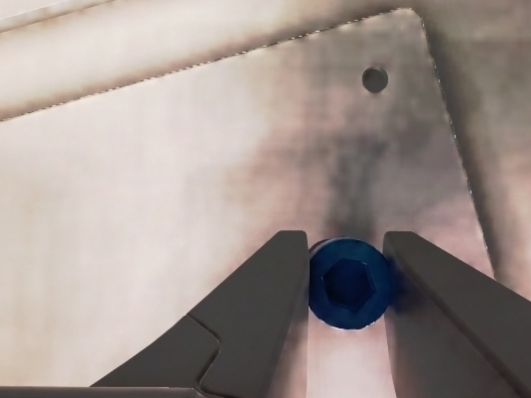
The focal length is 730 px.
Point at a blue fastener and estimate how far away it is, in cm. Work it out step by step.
Position in the image: (334, 286)
Opposite edges: (349, 237), (349, 330)
Size in pixels = 330 − 237 = 93 px
Real size ≈ 1.2 cm
Depth = focal length × real size / size in pixels = 730 × 1.2 / 93 = 9.4 cm
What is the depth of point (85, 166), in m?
0.12
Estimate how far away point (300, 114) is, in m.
0.12
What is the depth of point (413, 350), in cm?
8.6
